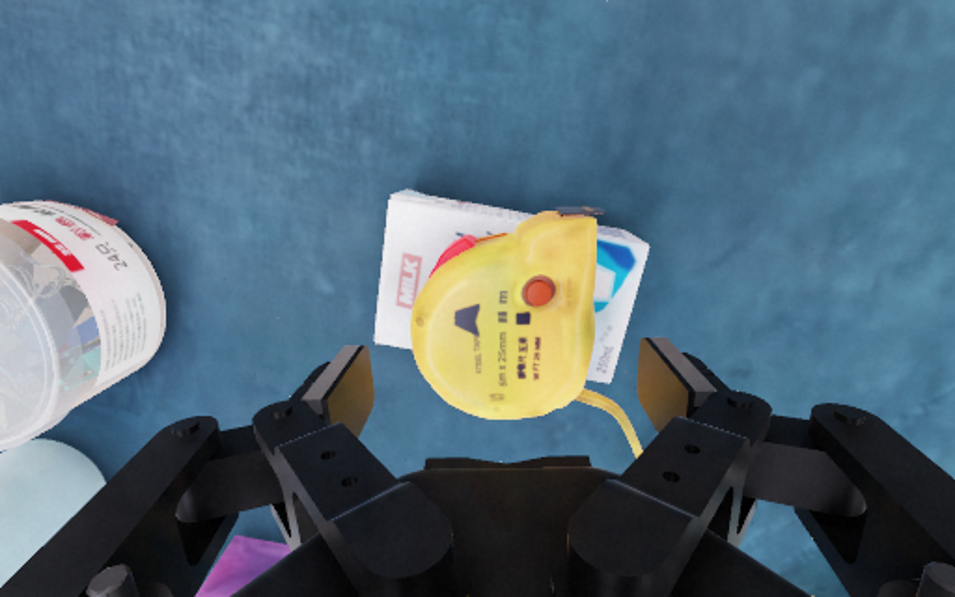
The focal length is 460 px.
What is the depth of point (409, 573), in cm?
5.3
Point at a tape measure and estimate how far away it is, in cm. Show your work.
Position in the image: (534, 299)
Endpoints: (416, 360), (594, 332)
Apparent size = √((594 - 416)² + (360 - 332)²) = 180 px
Actual size ≈ 6.4 cm
Depth = focal length · actual size / apparent size = 460 · 6.4 / 180 = 16.4 cm
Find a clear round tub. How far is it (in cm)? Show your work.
Position in the image: (66, 243)
Endpoints: (57, 201), (128, 374)
Apparent size = √((128 - 57)² + (374 - 201)²) = 187 px
Actual size ≈ 8.9 cm
Depth = focal length · actual size / apparent size = 460 · 8.9 / 187 = 21.9 cm
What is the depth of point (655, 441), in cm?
7.9
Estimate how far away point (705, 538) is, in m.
0.067
